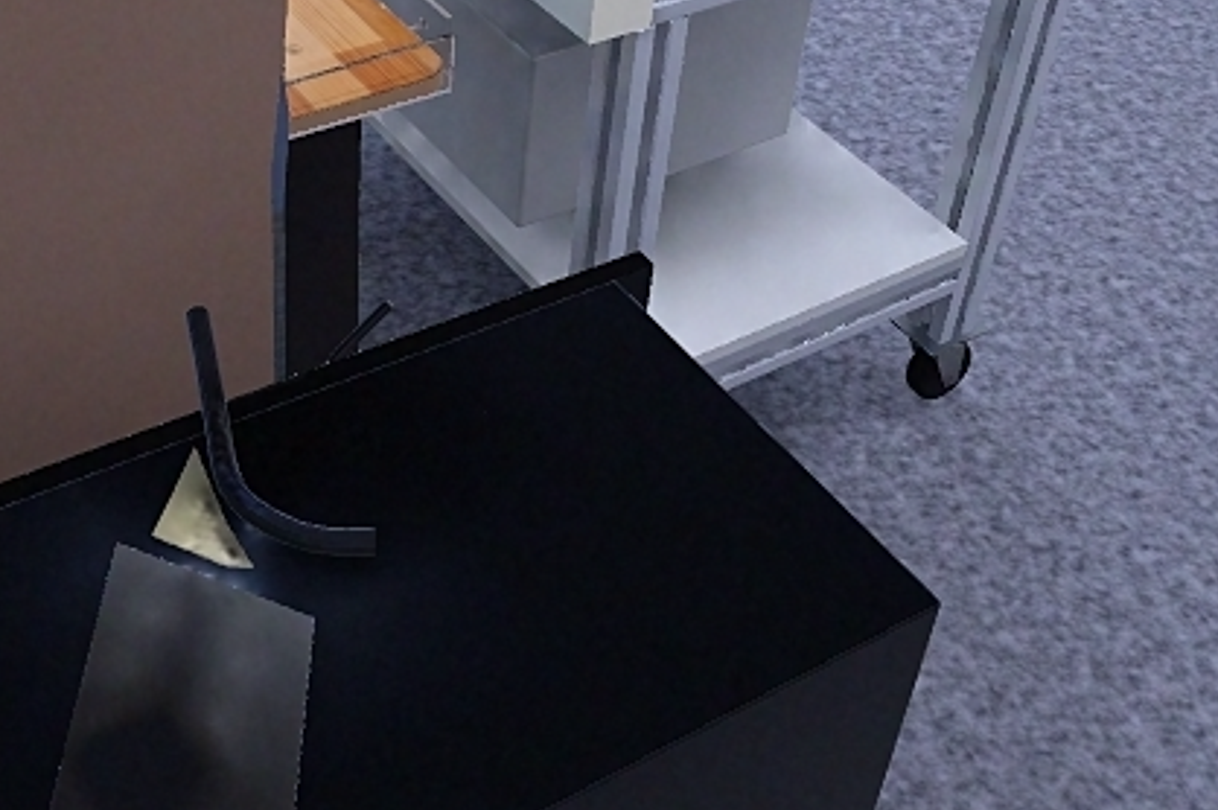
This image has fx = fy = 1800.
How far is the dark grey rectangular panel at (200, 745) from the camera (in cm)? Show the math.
Physical size ≈ 7.6 cm
Edges: (73, 713), (299, 770)
Size in the image = √((299 - 73)² + (770 - 713)²) = 233 px
Depth = focal length × physical size / size in the image = 1800 × 7.6 / 233 = 58.7 cm
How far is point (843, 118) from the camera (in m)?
1.878
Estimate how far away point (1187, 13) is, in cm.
209.9
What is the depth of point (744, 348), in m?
1.308
